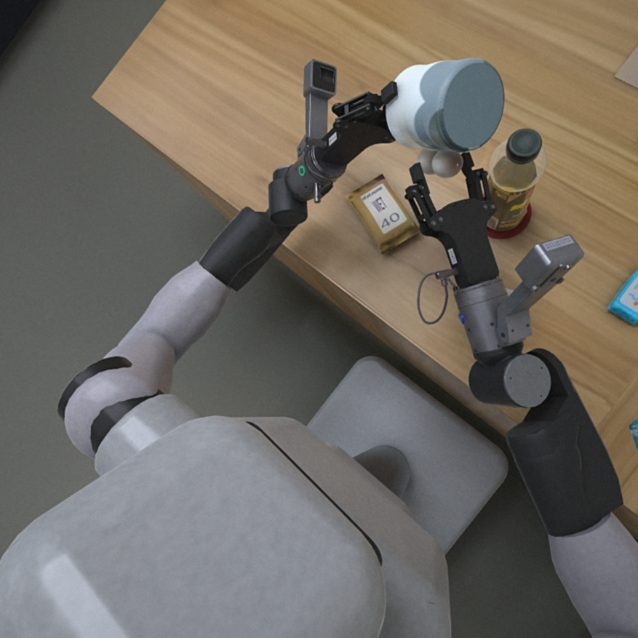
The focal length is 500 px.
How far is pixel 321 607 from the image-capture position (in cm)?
21.3

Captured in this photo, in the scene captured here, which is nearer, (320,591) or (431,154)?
(320,591)

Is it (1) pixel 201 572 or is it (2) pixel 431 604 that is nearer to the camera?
(1) pixel 201 572

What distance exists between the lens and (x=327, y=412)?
4.565ft

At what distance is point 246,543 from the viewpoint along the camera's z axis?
0.722 feet

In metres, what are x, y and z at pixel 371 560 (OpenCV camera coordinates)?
(0.025, 0.116, 0.242)

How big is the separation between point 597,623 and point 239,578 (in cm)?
52.3

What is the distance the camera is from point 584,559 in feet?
1.777

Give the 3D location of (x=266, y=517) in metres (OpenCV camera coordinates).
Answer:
(-0.024, 0.092, 0.231)

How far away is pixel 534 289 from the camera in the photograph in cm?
48.3

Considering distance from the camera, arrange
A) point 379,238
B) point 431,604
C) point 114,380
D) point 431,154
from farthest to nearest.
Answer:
1. point 379,238
2. point 431,154
3. point 114,380
4. point 431,604

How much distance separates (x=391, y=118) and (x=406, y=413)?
0.915m

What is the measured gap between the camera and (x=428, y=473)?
4.279 feet

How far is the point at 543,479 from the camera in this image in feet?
1.832

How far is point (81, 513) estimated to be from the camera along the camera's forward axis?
210mm

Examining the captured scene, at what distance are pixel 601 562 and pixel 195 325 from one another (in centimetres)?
58.1

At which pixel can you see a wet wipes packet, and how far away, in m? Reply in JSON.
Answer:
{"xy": [392, 212], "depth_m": 0.873}

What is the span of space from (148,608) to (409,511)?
1.748 ft
